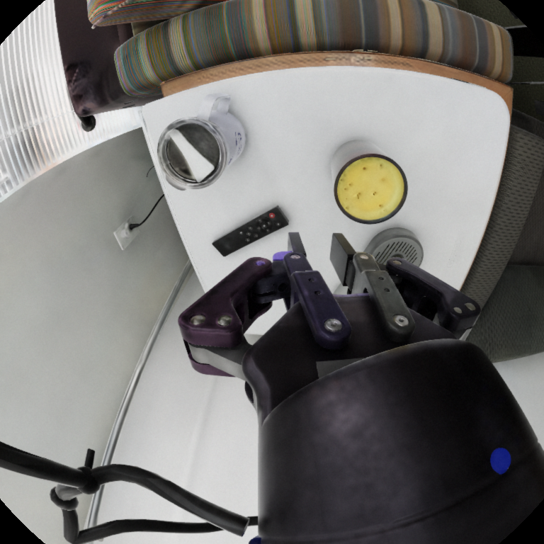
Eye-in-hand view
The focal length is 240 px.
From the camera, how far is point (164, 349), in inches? approximately 36.2in
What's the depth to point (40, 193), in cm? approximately 41.2cm
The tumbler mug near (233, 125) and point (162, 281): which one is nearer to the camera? the tumbler mug near (233, 125)
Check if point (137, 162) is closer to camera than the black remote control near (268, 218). nope
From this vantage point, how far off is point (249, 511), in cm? approximately 44.2cm
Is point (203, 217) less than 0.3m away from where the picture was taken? nope
